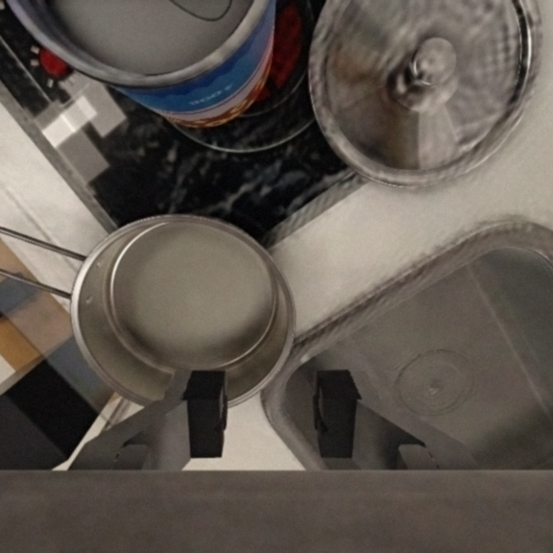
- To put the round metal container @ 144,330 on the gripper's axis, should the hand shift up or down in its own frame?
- down
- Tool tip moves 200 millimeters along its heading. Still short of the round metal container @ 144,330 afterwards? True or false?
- false
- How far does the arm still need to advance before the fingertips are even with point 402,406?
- 14.5 centimeters
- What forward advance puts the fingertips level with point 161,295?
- 7.4 centimeters
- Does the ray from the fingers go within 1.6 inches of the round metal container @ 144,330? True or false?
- false
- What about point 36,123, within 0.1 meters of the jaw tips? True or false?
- false
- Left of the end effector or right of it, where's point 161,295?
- left
